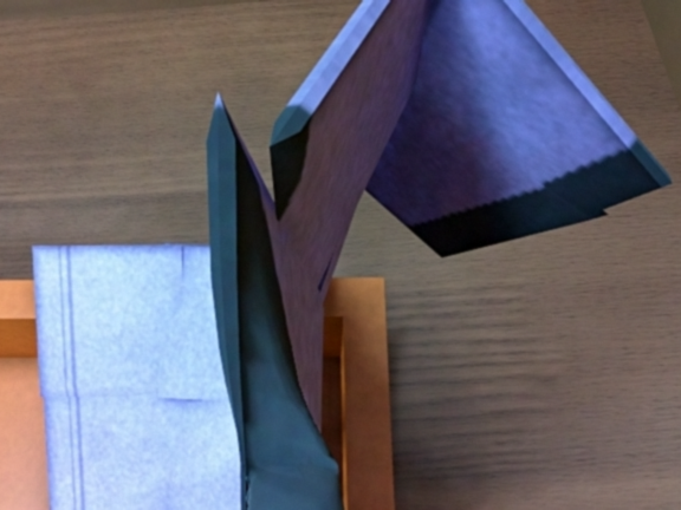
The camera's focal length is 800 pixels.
[request] Find the distance between the surface at x=6, y=451 and the camera.
[a] 4.3 in
[b] 17.5 in
[c] 35.4 in
[d] 8.6 in
[reply] [b] 17.5 in
[request] The surface at x=176, y=187 further away than the surface at x=64, y=407?
[a] Yes
[b] No
[reply] [a] Yes
[request] Does the surface at x=195, y=152 sit beyond the 30 in mark from the camera?
[a] Yes
[b] No
[reply] [b] No
[request] How far does the surface at x=348, y=390 lie from the point of view of this shot?
[a] 15.6 in
[b] 28.1 in
[c] 8.6 in
[d] 4.8 in
[reply] [a] 15.6 in
[request] What's the range from the camera to the surface at x=232, y=44?
[a] 11.4 in
[b] 22.7 in
[c] 2.9 in
[d] 5.7 in
[reply] [b] 22.7 in
[request] How far apart are the surface at x=64, y=407 and the surface at x=348, y=390 in real space, point to point?
[a] 2.7 in
[b] 5.9 in
[reply] [b] 5.9 in
